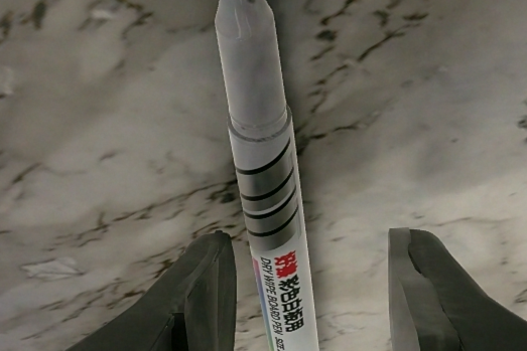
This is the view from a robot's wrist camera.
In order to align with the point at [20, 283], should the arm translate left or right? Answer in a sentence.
That's left.
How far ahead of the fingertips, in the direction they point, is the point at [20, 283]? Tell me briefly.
1.3 centimetres forward.
